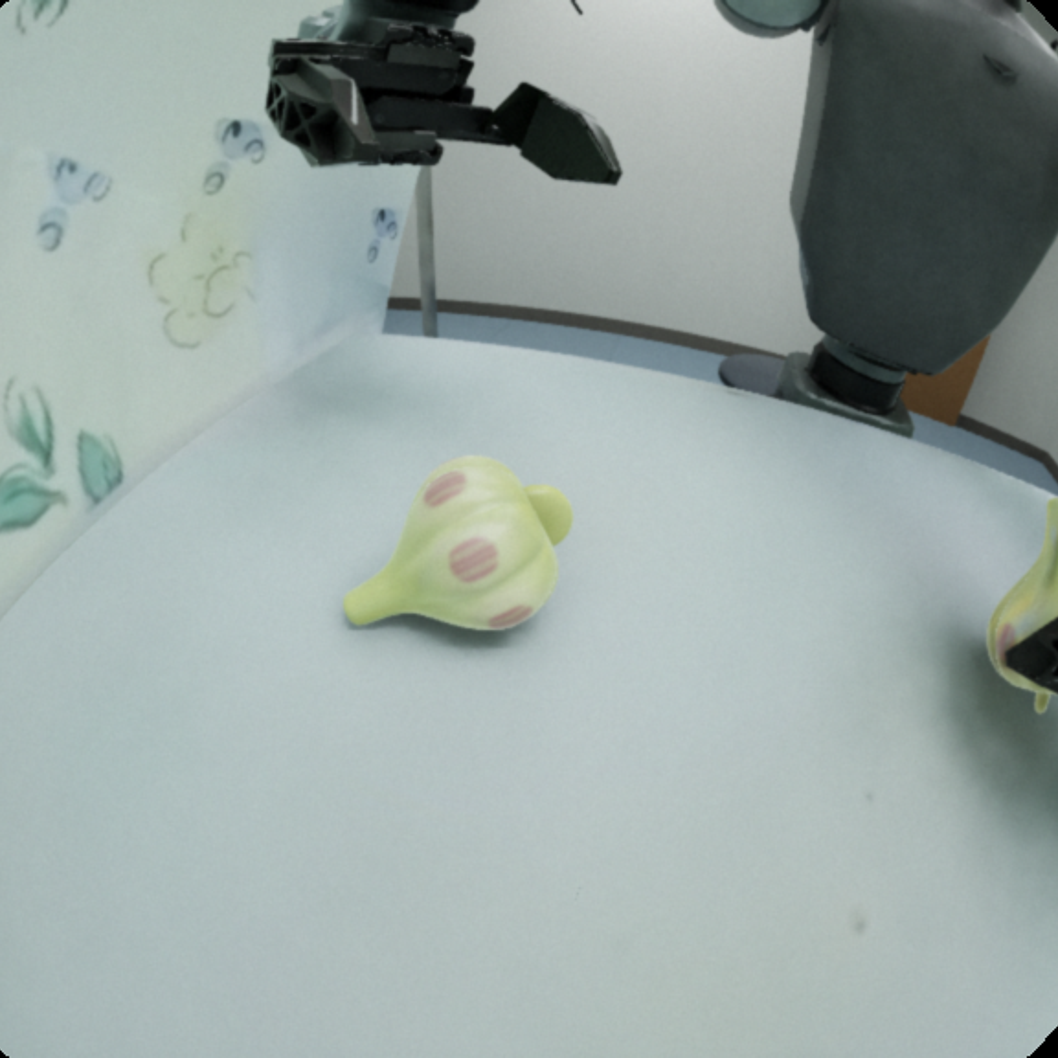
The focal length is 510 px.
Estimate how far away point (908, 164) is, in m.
0.180
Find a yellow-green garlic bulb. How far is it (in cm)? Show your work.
Position in the image: (469, 513)
Endpoints: (405, 521), (536, 611)
Span in pixels = √((536 - 405)² + (611 - 521)²) = 159 px
Actual span ≈ 5.0 cm
Distance = focal length × actual span / span in pixels = 510 × 5.0 / 159 = 16.0 cm
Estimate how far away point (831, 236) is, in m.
0.257
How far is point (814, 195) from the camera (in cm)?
24.7
